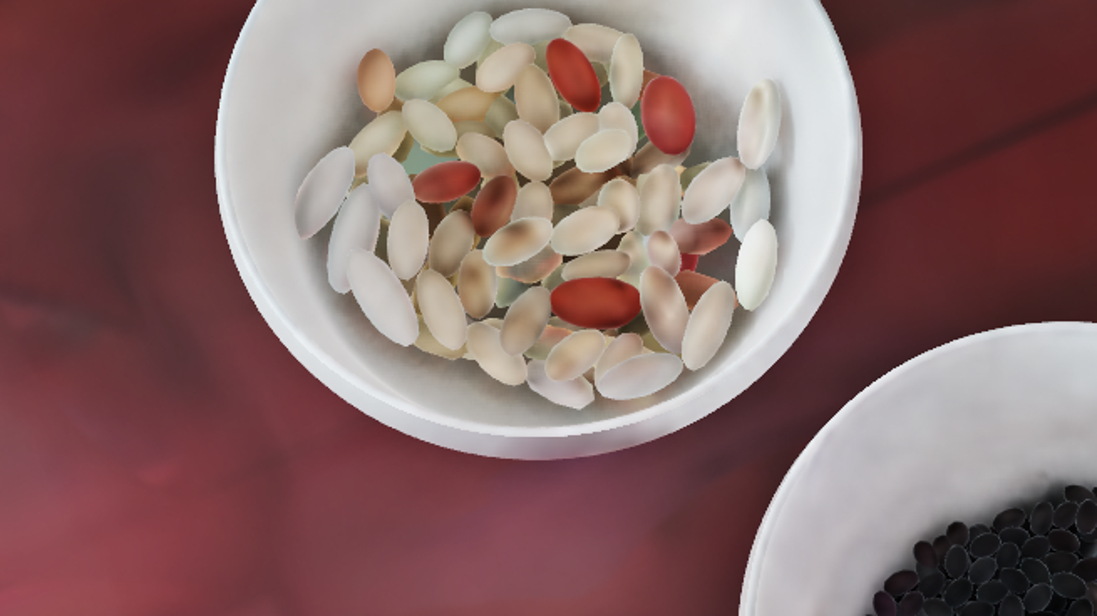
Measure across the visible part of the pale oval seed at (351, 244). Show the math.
Real span ≈ 2.3 cm
Edge pixels: (340, 292), (367, 184)
Span in pixels = sqrt((367 - 340)^2 + (292 - 184)^2) = 111 px
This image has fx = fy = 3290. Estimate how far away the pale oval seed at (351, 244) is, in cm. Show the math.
Distance = focal length * real span / span in pixels = 3290 * 2.3 / 111 = 68.2 cm
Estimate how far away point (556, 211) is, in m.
0.649
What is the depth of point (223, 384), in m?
0.659
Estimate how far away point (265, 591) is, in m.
0.643
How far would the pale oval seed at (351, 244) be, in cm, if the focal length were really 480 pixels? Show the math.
Distance = focal length * real span / span in pixels = 480 * 2.3 / 111 = 9.9 cm
